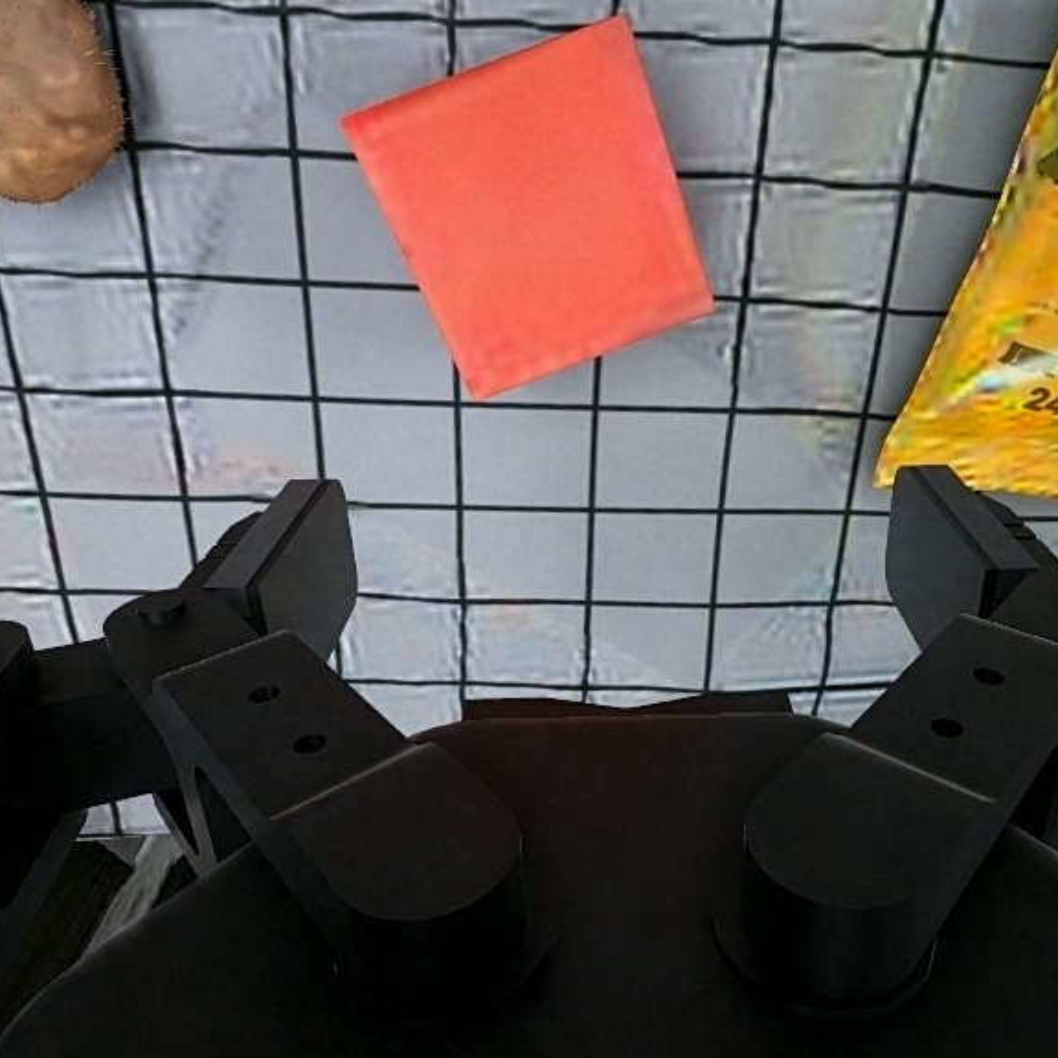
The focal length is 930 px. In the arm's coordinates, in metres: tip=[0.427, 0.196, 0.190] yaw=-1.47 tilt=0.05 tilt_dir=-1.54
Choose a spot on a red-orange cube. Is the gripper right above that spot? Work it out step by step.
Red-orange cube: at (513, 237)
Where the gripper would land: (597, 355)
Gap right in the image ~ -0.019 m
Gap up in the image ~ 0.030 m
Image right, in the arm's axes = (cos(yaw), sin(yaw)) = (cos(-1.47), sin(-1.47)) = (0.101, -0.995)
Image up, in the arm's axes = (-sin(yaw), cos(yaw)) = (0.995, 0.101)
Move = gap right * image right + gap up * image up = -0.019 * (0.101, -0.995) + 0.030 * (0.995, 0.101) = (0.028, 0.022) m
Target = tip + move = (0.427, 0.196) + (0.028, 0.022) = (0.455, 0.218) m
Distance to move = sqrt(0.028**2 + 0.022**2) = 0.036 m
Lined up (within 0.02 m)? 0.036 >= 0.02, so no
